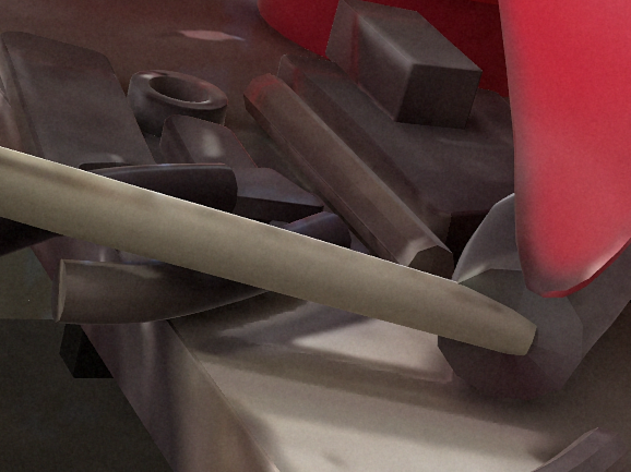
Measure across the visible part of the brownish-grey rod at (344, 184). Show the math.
Actual size ≈ 1.1 cm
Edges: (328, 200), (365, 164)
Size in the image = √((365 − 328)² + (200 − 164)²) = 52 px
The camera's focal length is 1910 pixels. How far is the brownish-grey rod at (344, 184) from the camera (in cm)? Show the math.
Distance = focal length × actual size ÷ size in the image = 1910 × 1.1 ÷ 52 = 40.4 cm
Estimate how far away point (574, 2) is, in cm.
36.7
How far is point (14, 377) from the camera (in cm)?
141.8
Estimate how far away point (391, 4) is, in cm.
51.0
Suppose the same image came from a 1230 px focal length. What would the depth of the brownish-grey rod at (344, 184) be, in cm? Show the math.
Distance = focal length × actual size ÷ size in the image = 1230 × 1.1 ÷ 52 = 26.0 cm
